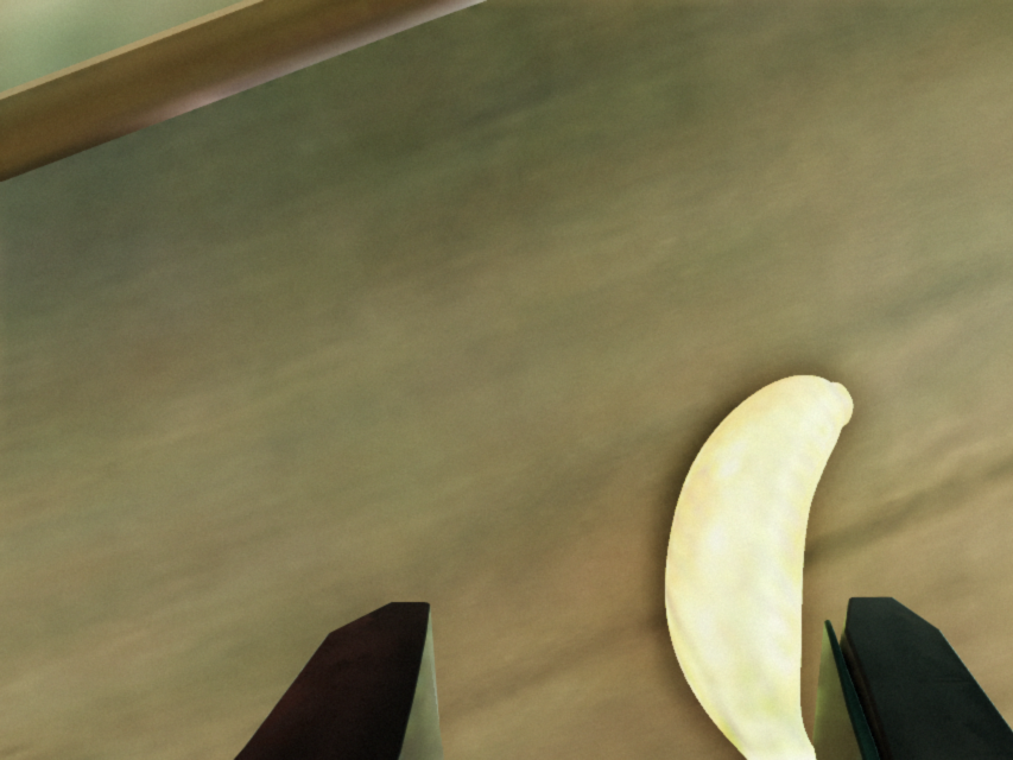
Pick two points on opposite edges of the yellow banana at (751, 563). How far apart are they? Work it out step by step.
True size ≈ 6.3 cm
Endpoints: (732, 743), (770, 384)
Size in pixels = √((770 − 732)² + (743 − 384)²) = 361 px
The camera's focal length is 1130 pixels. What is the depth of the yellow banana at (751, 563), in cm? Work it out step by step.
Distance from the camera = focal length × true size / size in pixels = 1130 × 6.3 / 361 = 19.7 cm
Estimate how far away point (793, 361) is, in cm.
20.9
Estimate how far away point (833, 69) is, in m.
0.207
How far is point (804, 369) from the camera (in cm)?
20.9
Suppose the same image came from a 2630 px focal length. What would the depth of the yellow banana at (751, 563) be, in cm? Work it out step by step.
Distance from the camera = focal length × true size / size in pixels = 2630 × 6.3 / 361 = 45.9 cm
